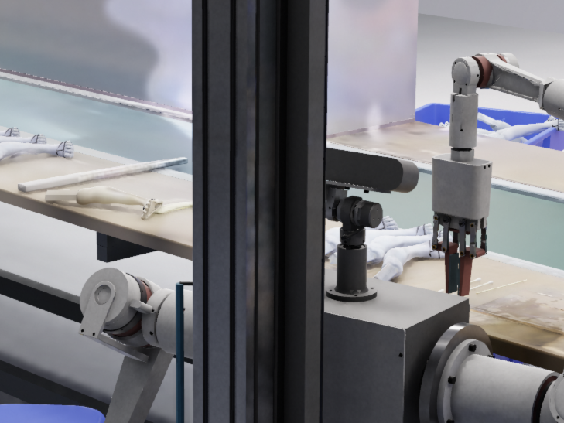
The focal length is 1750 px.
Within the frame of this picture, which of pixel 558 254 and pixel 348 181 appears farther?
pixel 558 254

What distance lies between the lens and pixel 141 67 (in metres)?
4.045

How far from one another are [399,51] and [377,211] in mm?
1592

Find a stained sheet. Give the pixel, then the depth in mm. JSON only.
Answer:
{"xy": [555, 314], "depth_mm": 2522}

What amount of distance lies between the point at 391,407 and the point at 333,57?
5.156 feet

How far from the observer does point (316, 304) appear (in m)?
2.115

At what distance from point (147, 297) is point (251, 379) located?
455 millimetres

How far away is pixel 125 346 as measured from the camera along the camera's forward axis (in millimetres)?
2514

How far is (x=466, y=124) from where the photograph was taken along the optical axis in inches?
98.60

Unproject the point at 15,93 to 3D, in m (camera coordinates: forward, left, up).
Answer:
(4.210, 0.640, 0.282)

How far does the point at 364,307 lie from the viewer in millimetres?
2259

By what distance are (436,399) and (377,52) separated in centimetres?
167.9

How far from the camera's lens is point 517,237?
2.972 metres

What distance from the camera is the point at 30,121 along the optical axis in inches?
153.39

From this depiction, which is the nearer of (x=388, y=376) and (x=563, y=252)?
(x=388, y=376)

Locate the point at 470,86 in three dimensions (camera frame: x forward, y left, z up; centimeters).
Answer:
(249.3, -26.8, 17.9)

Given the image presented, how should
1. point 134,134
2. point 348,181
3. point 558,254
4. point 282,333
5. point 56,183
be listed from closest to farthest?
point 282,333
point 348,181
point 558,254
point 56,183
point 134,134

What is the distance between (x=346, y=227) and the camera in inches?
89.70
